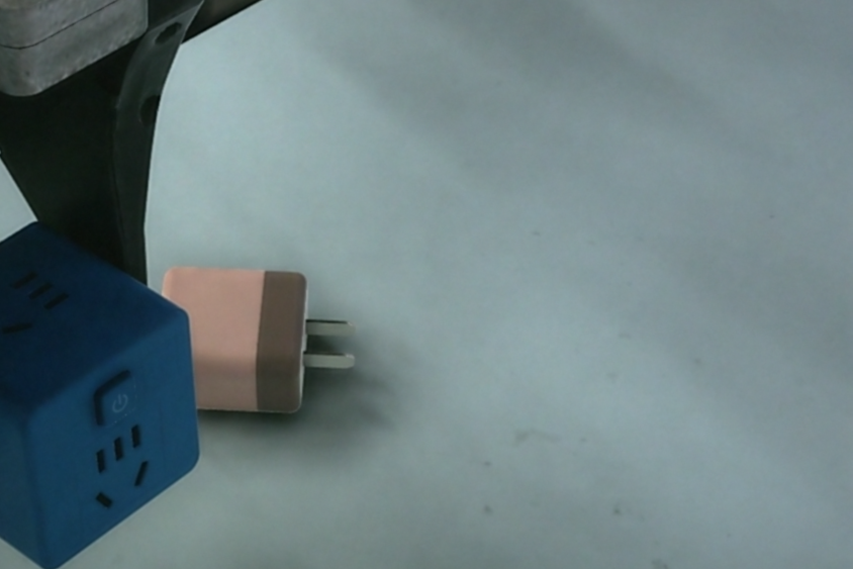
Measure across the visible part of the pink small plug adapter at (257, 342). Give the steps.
Real size ~ 4.5 cm
Edges: (254, 411), (261, 270)
Size in the image = sqrt((261 - 254)**2 + (411 - 270)**2) = 141 px
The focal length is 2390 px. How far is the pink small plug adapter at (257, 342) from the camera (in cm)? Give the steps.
Depth = focal length * real size / size in the image = 2390 * 4.5 / 141 = 76.3 cm
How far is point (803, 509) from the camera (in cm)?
72.8
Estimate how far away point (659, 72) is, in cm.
84.0
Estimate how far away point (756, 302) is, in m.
0.777
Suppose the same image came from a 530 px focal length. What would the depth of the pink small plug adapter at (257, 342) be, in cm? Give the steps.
Depth = focal length * real size / size in the image = 530 * 4.5 / 141 = 16.9 cm
